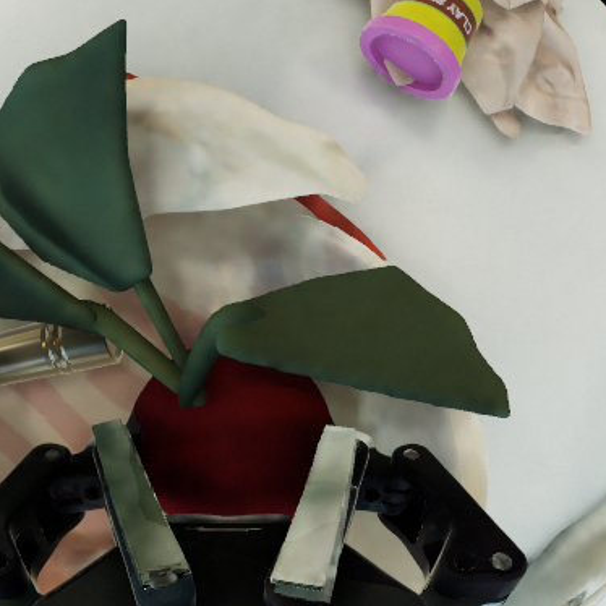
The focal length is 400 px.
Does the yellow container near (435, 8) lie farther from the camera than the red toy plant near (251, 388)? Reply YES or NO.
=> YES.
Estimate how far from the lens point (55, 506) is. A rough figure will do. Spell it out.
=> Ten centimetres.
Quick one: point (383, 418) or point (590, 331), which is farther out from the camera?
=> Point (590, 331).
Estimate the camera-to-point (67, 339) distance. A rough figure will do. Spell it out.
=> Fourteen centimetres.
